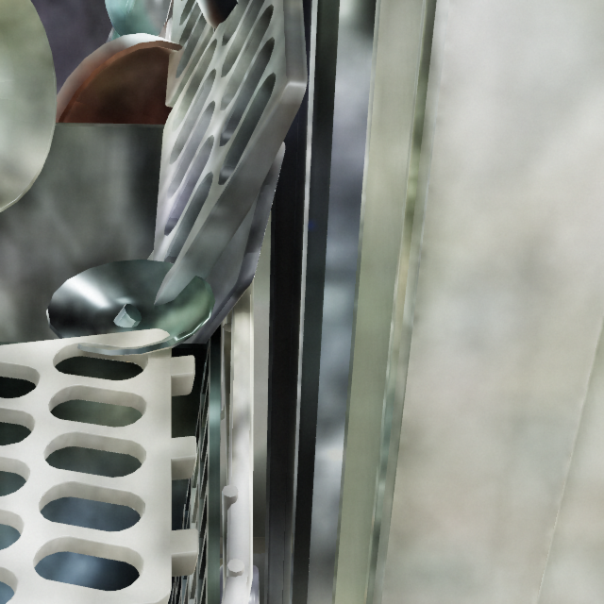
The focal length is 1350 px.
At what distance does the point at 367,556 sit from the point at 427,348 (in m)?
0.126

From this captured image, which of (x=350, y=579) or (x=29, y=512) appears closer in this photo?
(x=29, y=512)

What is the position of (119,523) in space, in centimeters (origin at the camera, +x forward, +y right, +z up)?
(39.1, -5.3, -6.4)

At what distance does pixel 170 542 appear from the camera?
290mm

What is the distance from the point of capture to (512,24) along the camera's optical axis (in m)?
0.332

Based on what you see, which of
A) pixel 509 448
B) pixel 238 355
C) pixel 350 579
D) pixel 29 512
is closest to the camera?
pixel 29 512

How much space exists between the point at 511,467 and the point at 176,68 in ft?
0.549

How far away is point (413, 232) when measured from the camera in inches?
15.27

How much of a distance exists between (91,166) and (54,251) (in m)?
0.036

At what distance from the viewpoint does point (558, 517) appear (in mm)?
469

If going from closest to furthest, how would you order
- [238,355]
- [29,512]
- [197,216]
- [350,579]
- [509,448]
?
1. [29,512]
2. [238,355]
3. [197,216]
4. [509,448]
5. [350,579]

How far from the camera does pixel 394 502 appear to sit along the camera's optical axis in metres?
0.447

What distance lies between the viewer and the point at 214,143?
0.352 meters

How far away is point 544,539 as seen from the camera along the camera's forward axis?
0.461 metres

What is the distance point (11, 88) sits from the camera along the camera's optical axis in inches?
16.01

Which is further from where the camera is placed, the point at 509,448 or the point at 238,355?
the point at 509,448

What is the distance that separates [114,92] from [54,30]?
0.363ft

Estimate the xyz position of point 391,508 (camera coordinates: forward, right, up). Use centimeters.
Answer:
(45.0, 3.0, -6.9)

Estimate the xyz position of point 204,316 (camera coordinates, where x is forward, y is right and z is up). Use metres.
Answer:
(0.334, -0.024, -0.004)

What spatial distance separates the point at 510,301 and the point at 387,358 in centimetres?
5.7

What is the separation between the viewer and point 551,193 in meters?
0.366

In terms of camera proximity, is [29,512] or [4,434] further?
[4,434]
